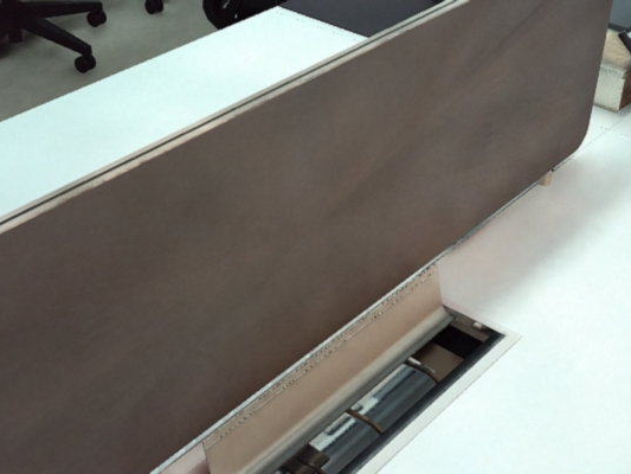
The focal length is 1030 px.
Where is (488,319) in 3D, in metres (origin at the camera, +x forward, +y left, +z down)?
(1.168, -0.197, 0.094)

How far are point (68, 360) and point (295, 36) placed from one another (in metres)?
1.12

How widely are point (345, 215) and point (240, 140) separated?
0.675ft

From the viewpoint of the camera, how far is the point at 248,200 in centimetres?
90.1

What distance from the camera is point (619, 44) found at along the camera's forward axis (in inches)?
64.37

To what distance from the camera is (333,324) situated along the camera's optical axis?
1.10 m

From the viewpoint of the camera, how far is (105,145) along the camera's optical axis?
1492 millimetres

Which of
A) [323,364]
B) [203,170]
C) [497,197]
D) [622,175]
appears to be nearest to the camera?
[203,170]

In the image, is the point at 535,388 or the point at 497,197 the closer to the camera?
the point at 535,388

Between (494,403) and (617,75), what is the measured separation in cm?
70.6

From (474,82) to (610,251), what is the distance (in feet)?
1.01

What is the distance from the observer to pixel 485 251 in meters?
1.28

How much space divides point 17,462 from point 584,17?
2.874ft

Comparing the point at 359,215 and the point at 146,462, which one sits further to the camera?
the point at 359,215

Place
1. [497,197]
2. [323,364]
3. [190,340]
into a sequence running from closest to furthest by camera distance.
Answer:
[190,340], [323,364], [497,197]

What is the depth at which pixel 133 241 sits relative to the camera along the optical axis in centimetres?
80.7

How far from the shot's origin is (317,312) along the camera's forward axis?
3.507ft

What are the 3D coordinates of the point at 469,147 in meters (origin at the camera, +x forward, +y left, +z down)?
(1.188, -0.178, -0.104)

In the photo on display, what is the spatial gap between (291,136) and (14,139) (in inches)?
28.50

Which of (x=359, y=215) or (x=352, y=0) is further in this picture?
(x=352, y=0)

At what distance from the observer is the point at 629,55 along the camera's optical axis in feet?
5.26

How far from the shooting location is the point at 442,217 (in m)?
1.20

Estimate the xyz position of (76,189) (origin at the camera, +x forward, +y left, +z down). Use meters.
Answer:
(0.748, 0.173, -0.035)
